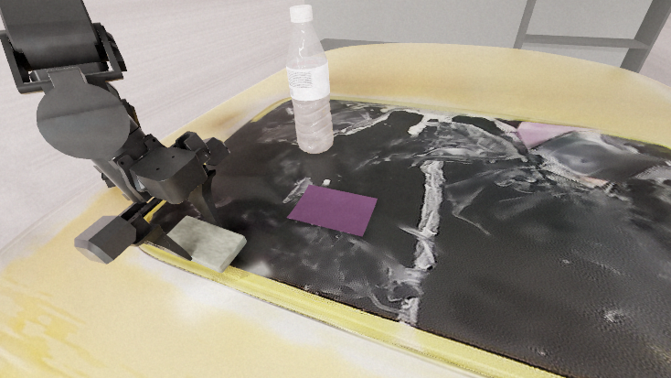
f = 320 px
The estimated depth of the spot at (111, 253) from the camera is 298mm.
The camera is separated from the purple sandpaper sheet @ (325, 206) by 453mm.
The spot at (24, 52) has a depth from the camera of 261mm.
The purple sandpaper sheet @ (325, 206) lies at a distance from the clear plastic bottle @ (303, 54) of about 221mm.
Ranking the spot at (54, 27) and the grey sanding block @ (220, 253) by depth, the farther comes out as the grey sanding block @ (220, 253).
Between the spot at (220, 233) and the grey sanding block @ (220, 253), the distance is 31mm.
